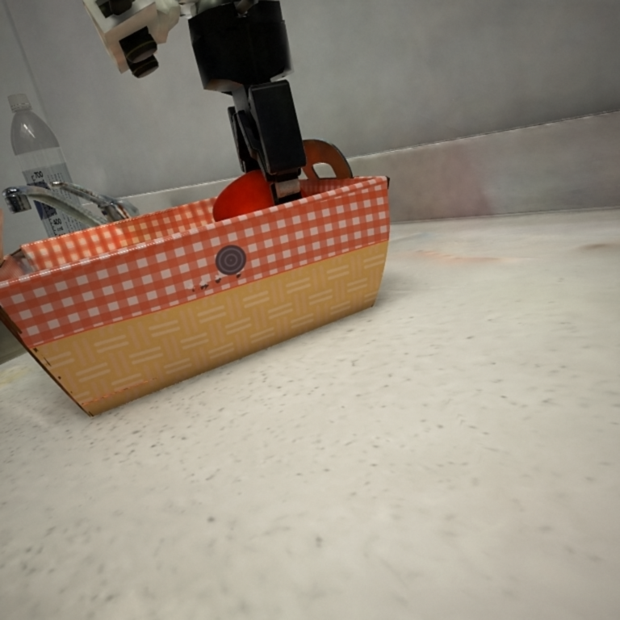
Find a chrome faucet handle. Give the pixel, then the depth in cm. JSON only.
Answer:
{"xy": [118, 211], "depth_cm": 70.6}

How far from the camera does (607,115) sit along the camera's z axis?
46.6 cm

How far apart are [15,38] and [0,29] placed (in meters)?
0.03

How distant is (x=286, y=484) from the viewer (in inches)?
8.20

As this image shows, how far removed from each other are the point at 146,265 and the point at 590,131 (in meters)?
0.45

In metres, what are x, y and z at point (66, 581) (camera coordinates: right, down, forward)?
(-0.092, 0.102, 0.184)

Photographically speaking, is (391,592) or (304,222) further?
(304,222)

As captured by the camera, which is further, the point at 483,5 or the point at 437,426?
the point at 483,5

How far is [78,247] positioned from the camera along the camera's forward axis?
1.367ft

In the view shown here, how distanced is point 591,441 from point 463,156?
43.8cm

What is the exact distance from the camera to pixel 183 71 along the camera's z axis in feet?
2.57

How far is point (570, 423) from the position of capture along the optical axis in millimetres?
206

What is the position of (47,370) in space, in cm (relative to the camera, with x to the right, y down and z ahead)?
(-15.5, 3.5, 28.8)

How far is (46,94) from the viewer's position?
1.04 meters

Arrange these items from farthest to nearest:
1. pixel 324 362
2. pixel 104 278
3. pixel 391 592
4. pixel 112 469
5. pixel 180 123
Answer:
pixel 180 123, pixel 324 362, pixel 104 278, pixel 112 469, pixel 391 592

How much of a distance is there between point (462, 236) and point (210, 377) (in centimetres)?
32.3

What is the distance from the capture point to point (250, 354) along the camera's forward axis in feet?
1.13

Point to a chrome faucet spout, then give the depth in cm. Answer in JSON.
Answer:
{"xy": [17, 203], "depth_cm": 53.7}

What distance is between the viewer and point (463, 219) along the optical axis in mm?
584
